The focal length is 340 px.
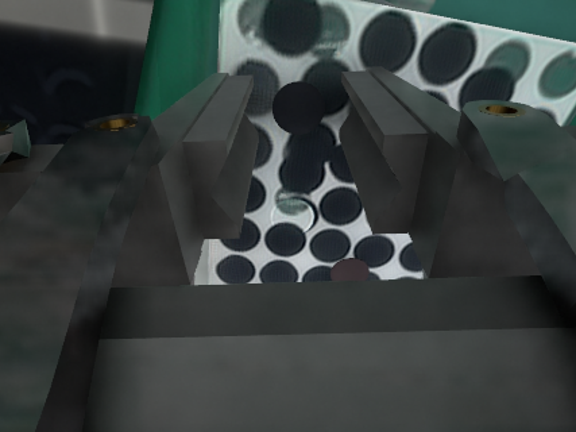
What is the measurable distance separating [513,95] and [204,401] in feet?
0.443

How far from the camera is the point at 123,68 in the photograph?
0.364ft

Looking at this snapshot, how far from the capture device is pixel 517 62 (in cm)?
10.9

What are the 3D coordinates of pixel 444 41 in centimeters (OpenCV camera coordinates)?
(4.9, -5.4, 10.6)

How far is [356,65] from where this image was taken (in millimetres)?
109

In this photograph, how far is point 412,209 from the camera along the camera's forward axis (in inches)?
2.62

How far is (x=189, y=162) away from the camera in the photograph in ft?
0.200

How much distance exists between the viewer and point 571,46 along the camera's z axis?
0.107 m

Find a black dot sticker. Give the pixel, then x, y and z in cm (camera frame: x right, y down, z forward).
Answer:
[301,105], at (0.4, -3.7, 11.3)

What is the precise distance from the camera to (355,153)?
92 mm

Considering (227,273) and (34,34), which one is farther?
(227,273)

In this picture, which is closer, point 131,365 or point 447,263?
point 131,365

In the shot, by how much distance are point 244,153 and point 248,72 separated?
0.111 ft

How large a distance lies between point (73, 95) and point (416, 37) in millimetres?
113

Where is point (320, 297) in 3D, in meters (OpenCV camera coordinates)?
(0.002, 0.006, 0.026)

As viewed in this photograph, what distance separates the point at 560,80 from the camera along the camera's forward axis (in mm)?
112

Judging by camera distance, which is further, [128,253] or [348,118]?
[348,118]

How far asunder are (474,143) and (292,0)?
80 mm
